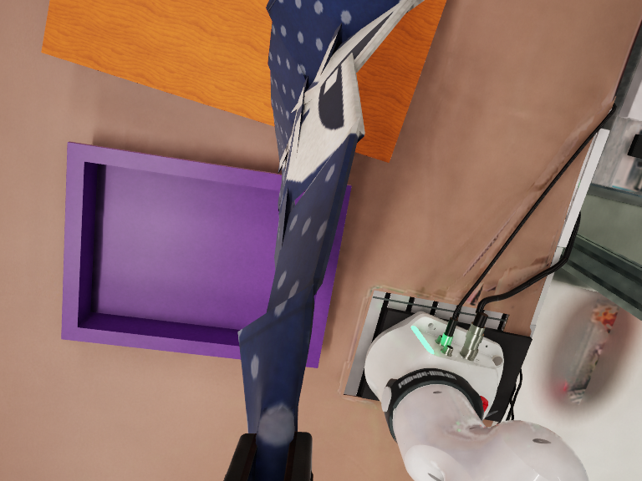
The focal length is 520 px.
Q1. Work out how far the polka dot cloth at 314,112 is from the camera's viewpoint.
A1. ~297 millimetres.

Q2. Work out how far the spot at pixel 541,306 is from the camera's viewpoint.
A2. ~856 millimetres.

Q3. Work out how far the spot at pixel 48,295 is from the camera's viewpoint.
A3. ~793 millimetres.

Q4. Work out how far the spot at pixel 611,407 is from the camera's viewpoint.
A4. ~1189 millimetres.

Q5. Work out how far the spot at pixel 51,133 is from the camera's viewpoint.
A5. ~725 millimetres.

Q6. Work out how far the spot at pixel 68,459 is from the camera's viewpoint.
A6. ~879 millimetres.

